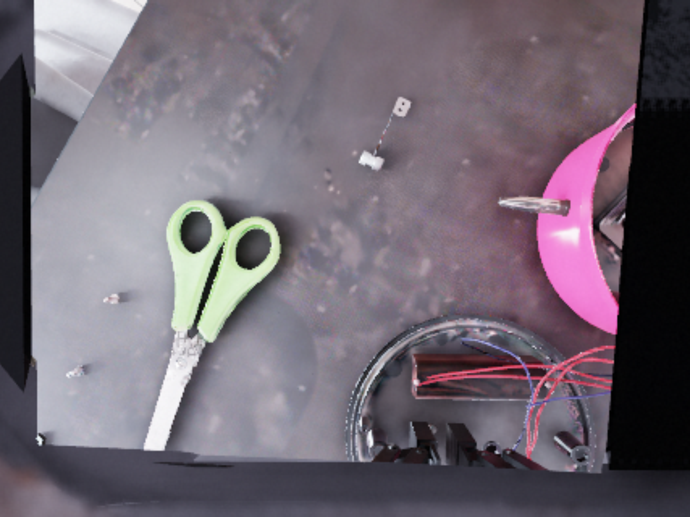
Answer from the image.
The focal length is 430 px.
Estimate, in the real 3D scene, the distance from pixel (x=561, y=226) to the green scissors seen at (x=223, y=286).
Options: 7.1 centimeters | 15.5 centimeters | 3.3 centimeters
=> 15.5 centimeters
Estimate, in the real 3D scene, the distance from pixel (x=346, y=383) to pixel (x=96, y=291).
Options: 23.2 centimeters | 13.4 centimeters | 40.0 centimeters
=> 13.4 centimeters
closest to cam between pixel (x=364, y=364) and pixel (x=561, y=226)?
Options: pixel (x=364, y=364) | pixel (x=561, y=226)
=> pixel (x=561, y=226)
